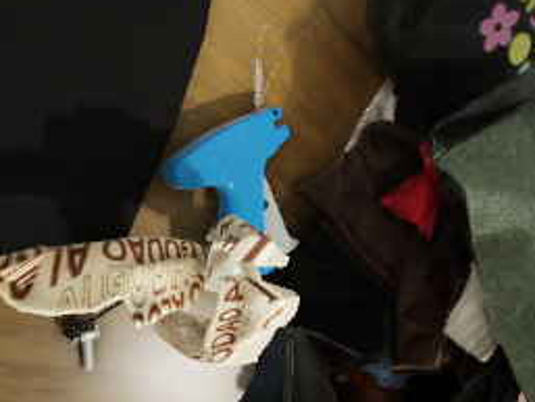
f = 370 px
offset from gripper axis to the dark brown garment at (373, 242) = right 0.08m and down 0.10m
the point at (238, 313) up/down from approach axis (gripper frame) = down 0.05m
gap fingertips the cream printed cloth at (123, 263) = 0.12m
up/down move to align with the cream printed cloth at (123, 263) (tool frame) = down 0.03m
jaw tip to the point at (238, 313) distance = 0.09m
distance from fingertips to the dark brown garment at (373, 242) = 0.26m
